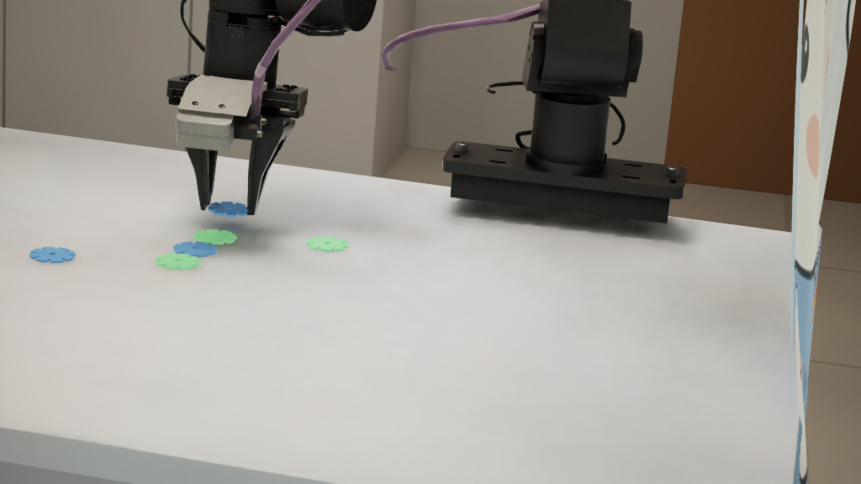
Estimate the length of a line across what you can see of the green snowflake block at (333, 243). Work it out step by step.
Physical span ≈ 3.3 cm
Edge pixels: (306, 243), (348, 243)
Apparent span = 348 - 306 = 42 px
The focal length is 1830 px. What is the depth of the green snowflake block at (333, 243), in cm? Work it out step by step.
Depth = focal length * physical span / apparent span = 1830 * 3.3 / 42 = 143.8 cm
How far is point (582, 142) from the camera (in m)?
1.487
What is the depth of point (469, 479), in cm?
103.1
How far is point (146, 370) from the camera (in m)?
1.149
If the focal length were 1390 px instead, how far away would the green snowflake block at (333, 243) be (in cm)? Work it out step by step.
Depth = focal length * physical span / apparent span = 1390 * 3.3 / 42 = 109.2 cm
